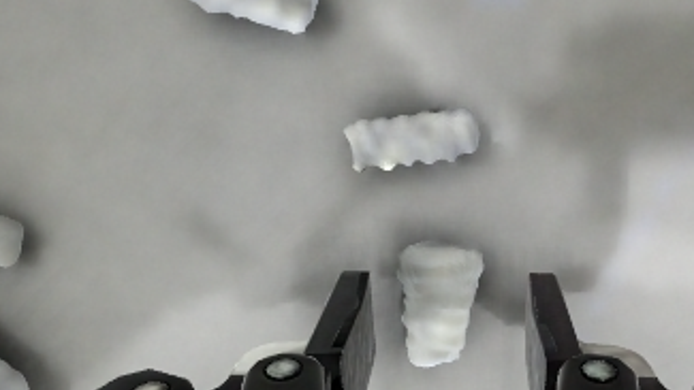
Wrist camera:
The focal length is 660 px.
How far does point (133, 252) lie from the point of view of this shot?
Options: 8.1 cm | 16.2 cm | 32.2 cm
16.2 cm
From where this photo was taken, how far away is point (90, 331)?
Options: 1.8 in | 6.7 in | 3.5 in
6.7 in
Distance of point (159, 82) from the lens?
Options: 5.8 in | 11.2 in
5.8 in
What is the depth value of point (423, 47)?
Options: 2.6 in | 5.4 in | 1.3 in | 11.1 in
5.4 in
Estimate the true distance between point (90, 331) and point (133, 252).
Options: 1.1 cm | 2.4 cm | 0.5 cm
2.4 cm
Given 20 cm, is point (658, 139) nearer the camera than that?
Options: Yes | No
Yes
